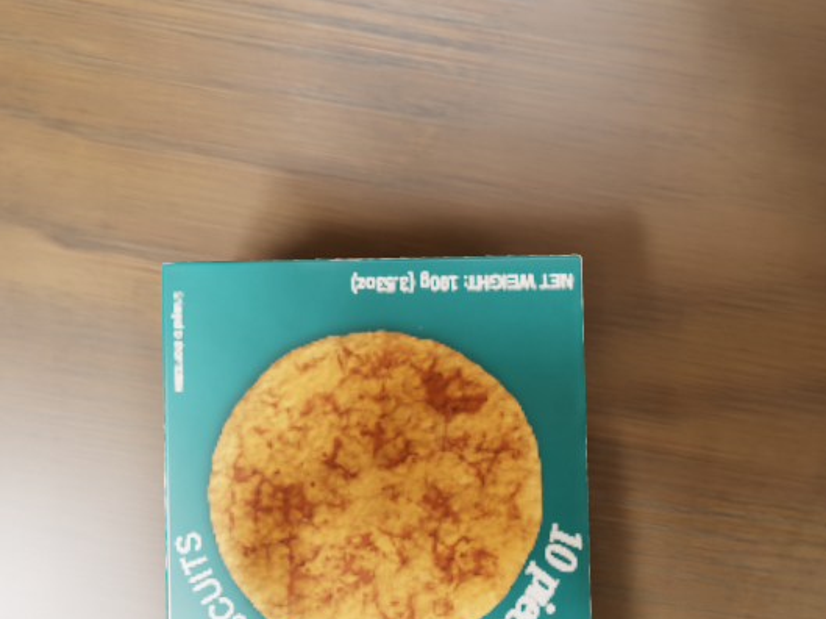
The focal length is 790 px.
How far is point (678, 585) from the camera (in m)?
0.18
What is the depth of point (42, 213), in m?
0.18
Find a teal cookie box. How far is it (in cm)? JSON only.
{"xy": [436, 410], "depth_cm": 14.2}
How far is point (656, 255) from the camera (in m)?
0.19
